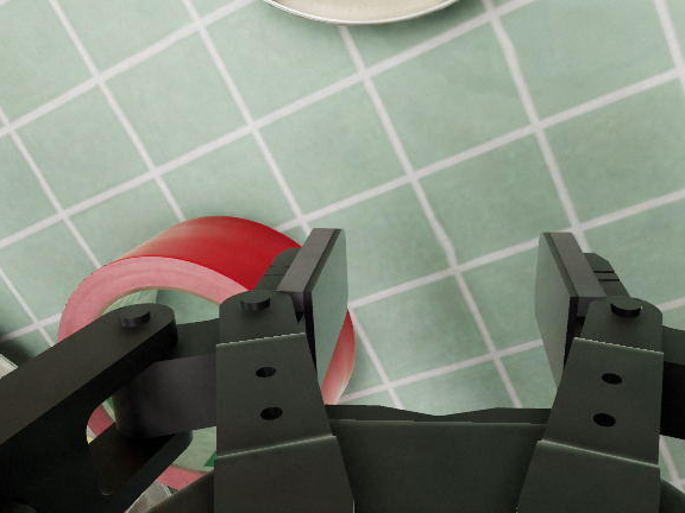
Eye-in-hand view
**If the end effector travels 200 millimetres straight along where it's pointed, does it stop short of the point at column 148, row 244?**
No

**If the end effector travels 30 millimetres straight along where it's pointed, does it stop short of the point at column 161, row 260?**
Yes

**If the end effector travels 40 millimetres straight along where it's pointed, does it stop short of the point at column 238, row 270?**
Yes

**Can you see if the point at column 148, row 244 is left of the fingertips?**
Yes

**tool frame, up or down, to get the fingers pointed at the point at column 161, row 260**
down

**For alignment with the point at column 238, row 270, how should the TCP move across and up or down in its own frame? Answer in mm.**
left 68, down 26

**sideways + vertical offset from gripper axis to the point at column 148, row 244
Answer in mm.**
left 105, down 23

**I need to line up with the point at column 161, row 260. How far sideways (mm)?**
left 93

